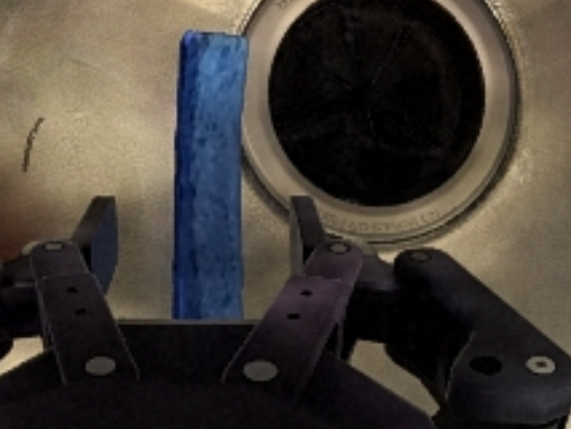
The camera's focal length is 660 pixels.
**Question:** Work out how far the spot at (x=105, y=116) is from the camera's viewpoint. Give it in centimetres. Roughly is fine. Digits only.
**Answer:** 24

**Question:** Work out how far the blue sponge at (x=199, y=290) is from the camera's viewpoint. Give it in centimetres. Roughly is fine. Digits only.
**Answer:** 18

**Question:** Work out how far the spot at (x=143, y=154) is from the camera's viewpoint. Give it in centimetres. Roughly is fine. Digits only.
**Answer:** 24

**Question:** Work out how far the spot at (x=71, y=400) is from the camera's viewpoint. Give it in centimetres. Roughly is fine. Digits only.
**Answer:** 7

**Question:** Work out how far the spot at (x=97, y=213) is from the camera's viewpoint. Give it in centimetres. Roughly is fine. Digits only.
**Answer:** 18

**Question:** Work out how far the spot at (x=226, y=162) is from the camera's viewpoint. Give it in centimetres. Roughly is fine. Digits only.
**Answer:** 19

